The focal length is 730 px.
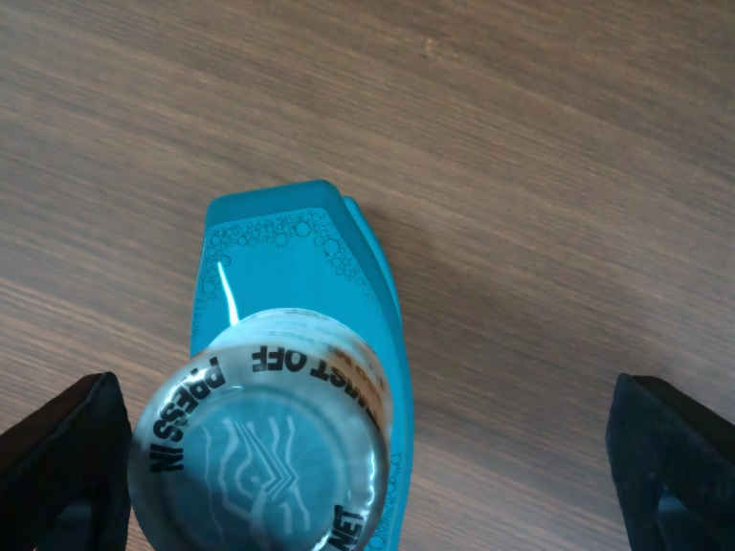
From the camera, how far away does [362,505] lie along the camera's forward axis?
84 mm

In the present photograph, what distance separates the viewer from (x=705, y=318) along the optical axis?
0.254 m

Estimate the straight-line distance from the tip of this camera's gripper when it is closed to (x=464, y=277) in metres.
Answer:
0.160

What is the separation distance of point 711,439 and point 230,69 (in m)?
0.214

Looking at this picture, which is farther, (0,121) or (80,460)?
(0,121)

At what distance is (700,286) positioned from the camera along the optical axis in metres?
0.254

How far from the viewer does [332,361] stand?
3.50 inches

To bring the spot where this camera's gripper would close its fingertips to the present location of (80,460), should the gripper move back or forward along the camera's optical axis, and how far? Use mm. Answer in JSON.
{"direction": "back", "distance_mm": 19}

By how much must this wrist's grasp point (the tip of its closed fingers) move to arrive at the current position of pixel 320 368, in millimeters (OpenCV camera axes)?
(-7, -7, -15)

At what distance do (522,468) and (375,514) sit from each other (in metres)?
0.188

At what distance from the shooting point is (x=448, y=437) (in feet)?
0.853

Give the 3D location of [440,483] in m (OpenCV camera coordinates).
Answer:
(0.026, 0.075, 0.261)

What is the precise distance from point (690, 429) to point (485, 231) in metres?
0.179

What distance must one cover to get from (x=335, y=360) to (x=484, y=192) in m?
0.174

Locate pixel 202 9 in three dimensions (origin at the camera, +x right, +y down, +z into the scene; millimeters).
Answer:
(-57, -92, 251)

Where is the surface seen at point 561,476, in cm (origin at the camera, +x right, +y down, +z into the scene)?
(6.9, 7.2, 26.0)

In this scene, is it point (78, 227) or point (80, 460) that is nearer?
point (80, 460)

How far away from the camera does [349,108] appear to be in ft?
0.828

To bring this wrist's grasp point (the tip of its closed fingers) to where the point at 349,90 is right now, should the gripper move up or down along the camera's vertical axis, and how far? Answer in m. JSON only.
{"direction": "up", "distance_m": 0.082}

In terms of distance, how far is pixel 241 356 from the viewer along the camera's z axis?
0.084 m

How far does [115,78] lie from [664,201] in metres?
0.196

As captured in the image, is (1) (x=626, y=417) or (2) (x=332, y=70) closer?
(1) (x=626, y=417)

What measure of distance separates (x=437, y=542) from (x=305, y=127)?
0.156 meters

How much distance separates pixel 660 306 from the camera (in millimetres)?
255

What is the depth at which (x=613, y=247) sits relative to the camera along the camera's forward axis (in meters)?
0.253
